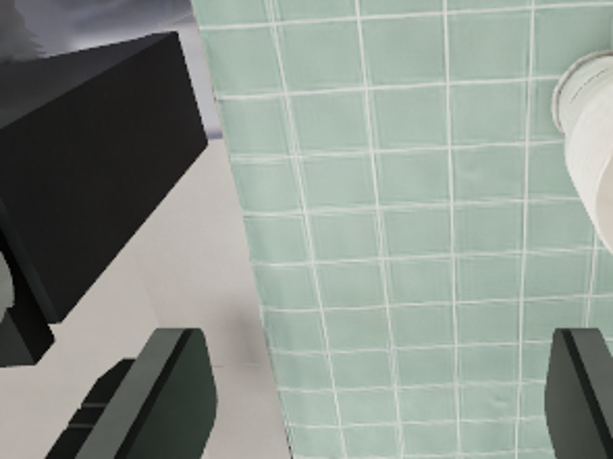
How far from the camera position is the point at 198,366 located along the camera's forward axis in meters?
0.11

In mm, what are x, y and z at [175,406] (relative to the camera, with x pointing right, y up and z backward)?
(-19, -28, -98)

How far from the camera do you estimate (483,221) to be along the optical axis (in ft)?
1.24

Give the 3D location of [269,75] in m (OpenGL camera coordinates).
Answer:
(-0.018, 0.089, -0.355)

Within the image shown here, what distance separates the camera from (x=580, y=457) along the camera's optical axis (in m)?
0.08

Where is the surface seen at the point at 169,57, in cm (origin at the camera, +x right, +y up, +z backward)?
(-14.2, 19.1, -69.8)

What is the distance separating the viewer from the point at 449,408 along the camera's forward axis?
18.10 inches

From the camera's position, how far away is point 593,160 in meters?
0.23

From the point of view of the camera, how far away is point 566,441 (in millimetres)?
90

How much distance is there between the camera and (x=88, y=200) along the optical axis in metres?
0.52

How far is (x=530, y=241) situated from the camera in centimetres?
37.8

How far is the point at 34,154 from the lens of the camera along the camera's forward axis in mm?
463
